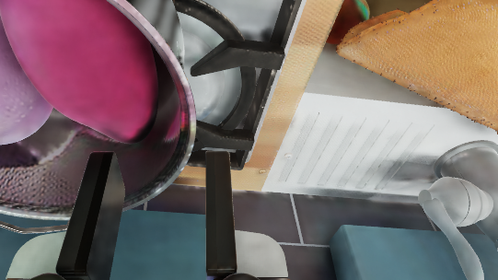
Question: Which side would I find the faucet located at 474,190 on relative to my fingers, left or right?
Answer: Right for the faucet located at 474,190.

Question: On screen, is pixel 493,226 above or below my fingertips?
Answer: Pixel 493,226 appears below the fingertips in the photo.

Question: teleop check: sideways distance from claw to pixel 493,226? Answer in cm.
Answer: It's 21.8 centimeters to the right.

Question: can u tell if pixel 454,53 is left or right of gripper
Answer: I'd say right.

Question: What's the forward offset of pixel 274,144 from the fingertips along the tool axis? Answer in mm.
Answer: Something like 121 millimeters.

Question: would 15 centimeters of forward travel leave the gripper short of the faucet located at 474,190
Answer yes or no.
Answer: No

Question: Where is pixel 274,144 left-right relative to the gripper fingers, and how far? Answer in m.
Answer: About 0.069 meters to the right, I think.

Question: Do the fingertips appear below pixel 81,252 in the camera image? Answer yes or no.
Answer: No.

